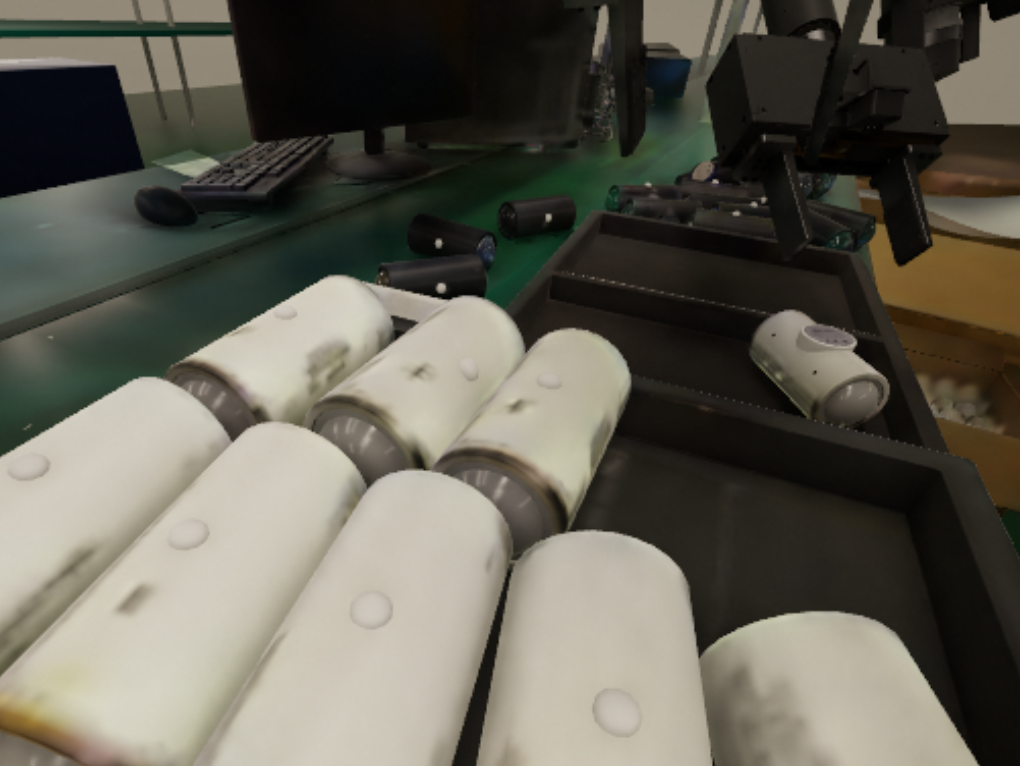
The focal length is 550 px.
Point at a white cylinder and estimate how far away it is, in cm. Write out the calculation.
Location: (375, 697)
Endpoints: (236, 698), (451, 760)
Size in pixels = sqrt((451 - 236)^2 + (760 - 698)^2) = 224 px
Physical size ≈ 4.8 cm
Depth = focal length * physical size / size in pixels = 550 * 4.8 / 224 = 11.8 cm
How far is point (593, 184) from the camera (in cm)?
104.1
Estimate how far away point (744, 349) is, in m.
0.521
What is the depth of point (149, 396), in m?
0.187
